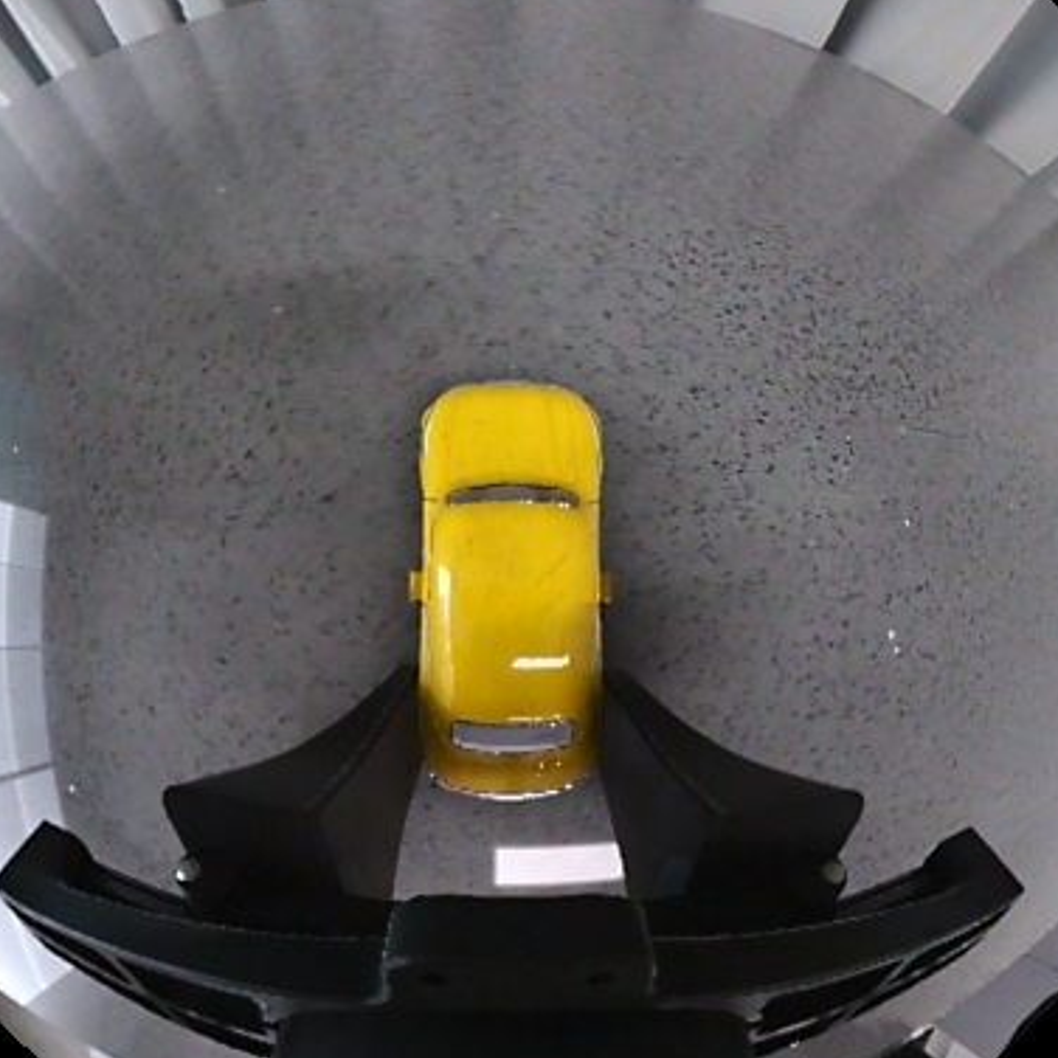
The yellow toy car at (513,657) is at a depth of 9.3 centimeters.
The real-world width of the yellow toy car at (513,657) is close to 4.6 centimeters.
